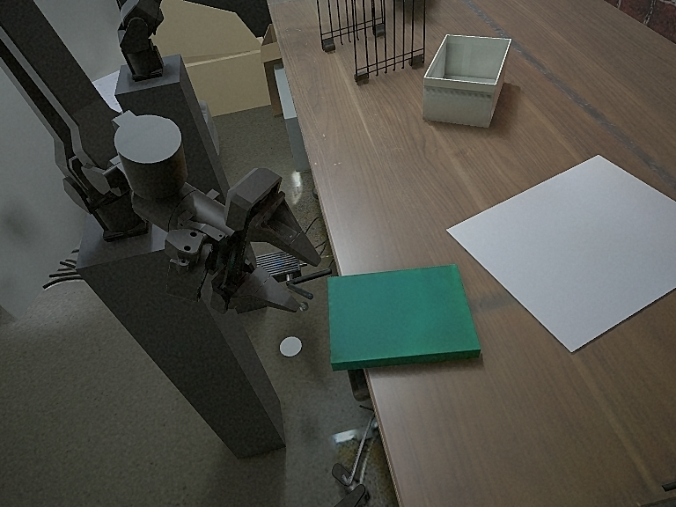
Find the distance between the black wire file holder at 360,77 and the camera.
887 mm.
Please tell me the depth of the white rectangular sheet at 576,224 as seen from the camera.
597 mm.
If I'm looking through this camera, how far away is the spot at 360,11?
1121 mm.
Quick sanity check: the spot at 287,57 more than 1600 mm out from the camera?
No.
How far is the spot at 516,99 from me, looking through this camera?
805 mm.
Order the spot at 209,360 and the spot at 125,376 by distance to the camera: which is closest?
The spot at 209,360.
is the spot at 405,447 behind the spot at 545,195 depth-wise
No.
